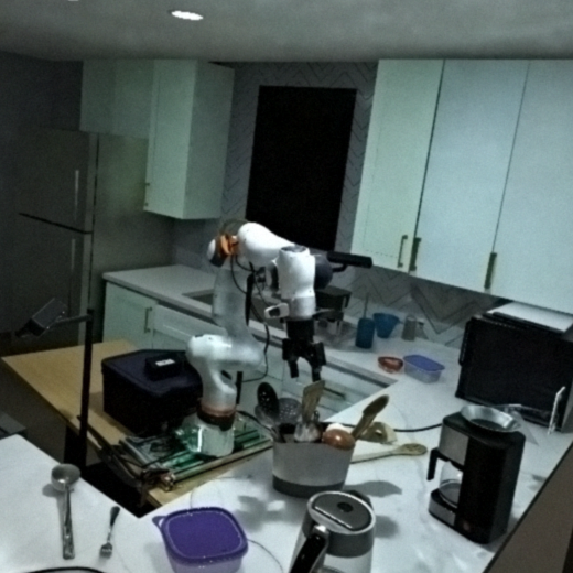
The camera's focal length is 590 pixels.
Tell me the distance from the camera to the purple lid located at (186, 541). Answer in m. 1.21m or so.
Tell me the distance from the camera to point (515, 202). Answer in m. 2.38m or so.
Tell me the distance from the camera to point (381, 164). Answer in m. 2.69m or so.
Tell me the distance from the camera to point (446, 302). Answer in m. 2.93m or so.
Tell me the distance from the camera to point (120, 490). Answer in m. 2.57m or so.
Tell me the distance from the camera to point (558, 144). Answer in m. 2.26m or so.
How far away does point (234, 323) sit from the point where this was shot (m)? Close to 1.91m.
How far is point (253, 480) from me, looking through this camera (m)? About 1.56m.
